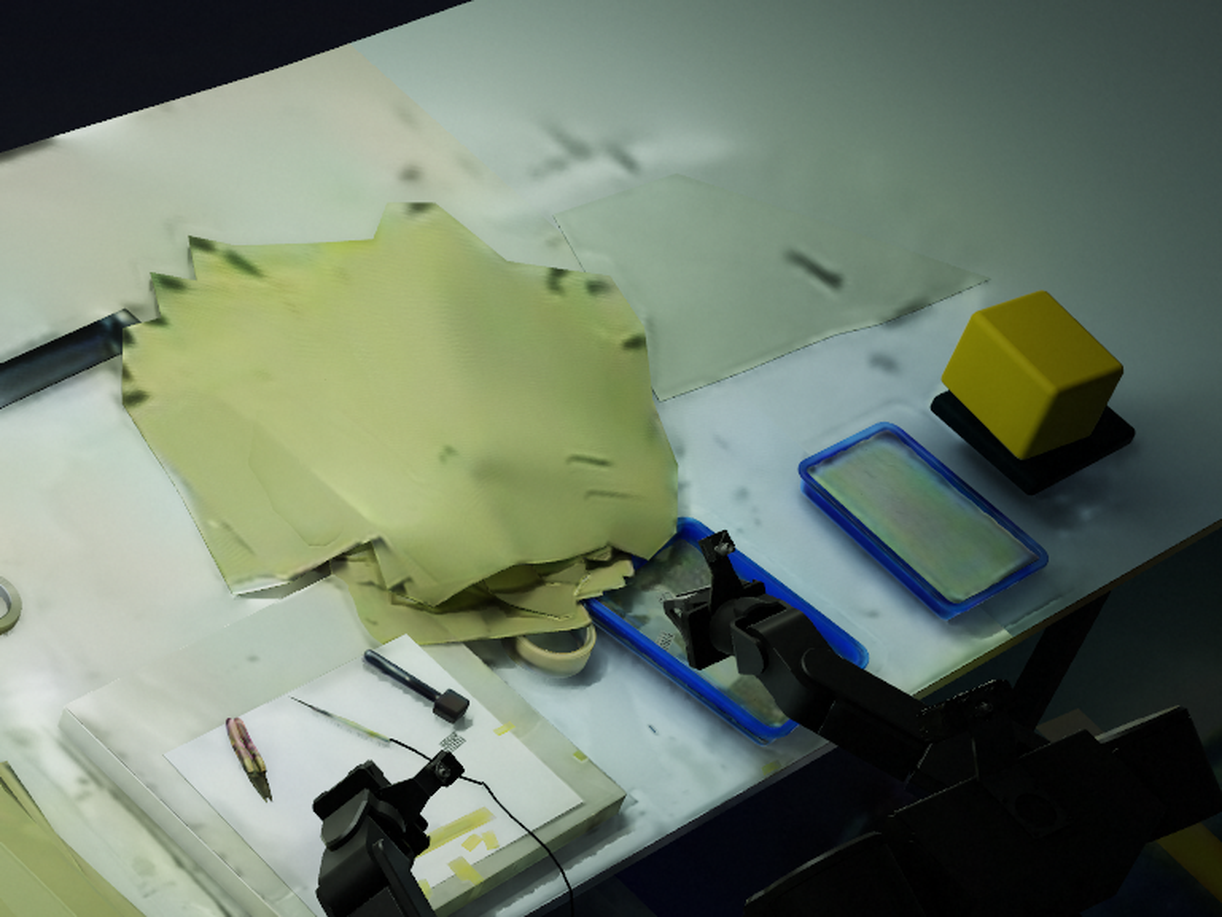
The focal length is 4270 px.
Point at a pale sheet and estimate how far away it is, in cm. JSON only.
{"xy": [707, 287], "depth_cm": 510.6}
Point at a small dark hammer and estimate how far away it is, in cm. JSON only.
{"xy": [444, 702], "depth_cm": 437.0}
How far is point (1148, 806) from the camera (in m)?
3.841
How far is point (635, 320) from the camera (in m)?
4.965
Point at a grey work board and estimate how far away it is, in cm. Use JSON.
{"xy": [129, 715], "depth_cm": 424.3}
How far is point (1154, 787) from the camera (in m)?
3.896
